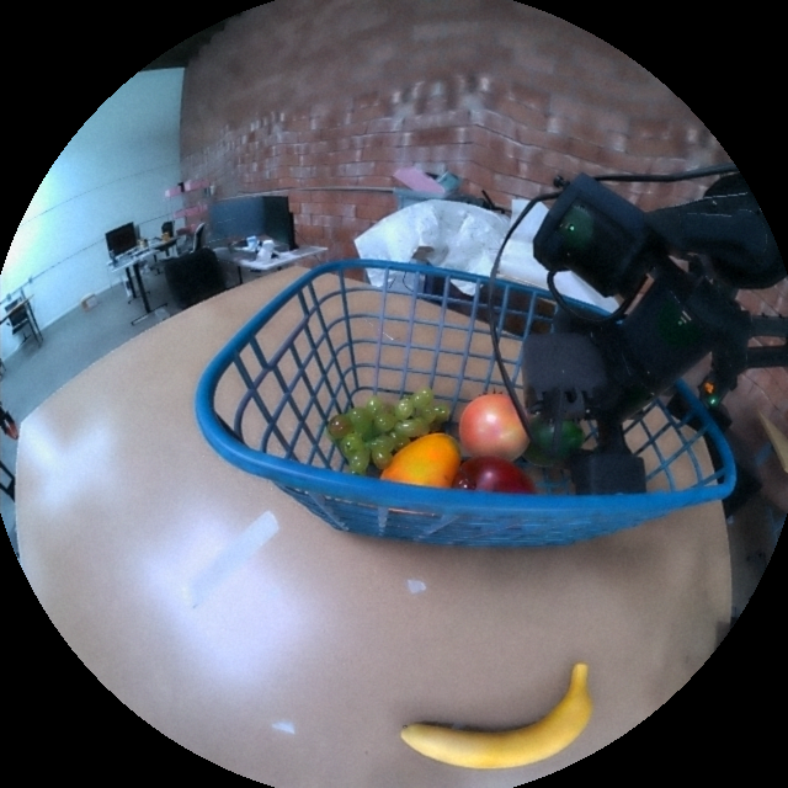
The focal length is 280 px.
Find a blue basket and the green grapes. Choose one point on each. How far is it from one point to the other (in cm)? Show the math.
Blue basket: at (512, 511), depth ≈ 7.6 cm
Green grapes: at (349, 435), depth ≈ 23.5 cm
Gap in the image plane ≈ 7.4 cm
Depth gap = 23.5 − 7.6 = 15.9 cm
Straight-line distance = √(gap in the image plane² + depth gap²) = √(7.4² + 15.9²) = 17.5 cm
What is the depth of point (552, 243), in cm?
13.6
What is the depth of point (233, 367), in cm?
39.4
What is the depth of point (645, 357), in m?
0.117
